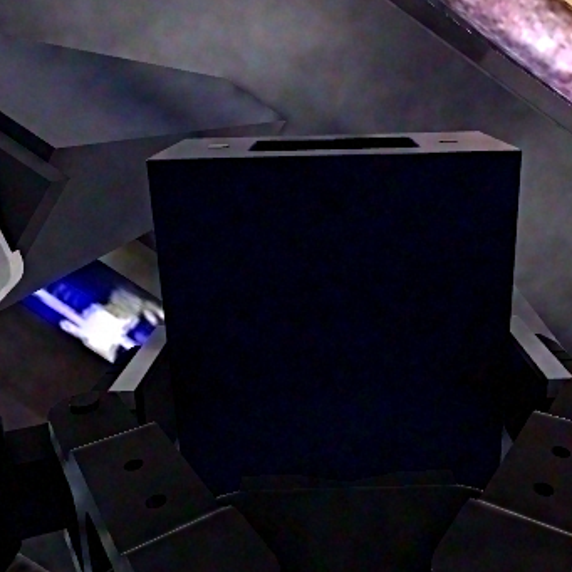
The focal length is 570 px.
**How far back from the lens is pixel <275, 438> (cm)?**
Pixel <275, 438> sits about 14cm away.

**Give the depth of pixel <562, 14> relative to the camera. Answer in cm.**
Depth: 38cm.

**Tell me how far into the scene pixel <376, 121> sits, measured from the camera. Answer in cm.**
Somewhere near 107cm.

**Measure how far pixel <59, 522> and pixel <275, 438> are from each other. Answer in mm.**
Close to 49mm.

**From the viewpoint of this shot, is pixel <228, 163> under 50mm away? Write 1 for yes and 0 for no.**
0

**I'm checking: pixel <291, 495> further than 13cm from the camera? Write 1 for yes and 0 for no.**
0

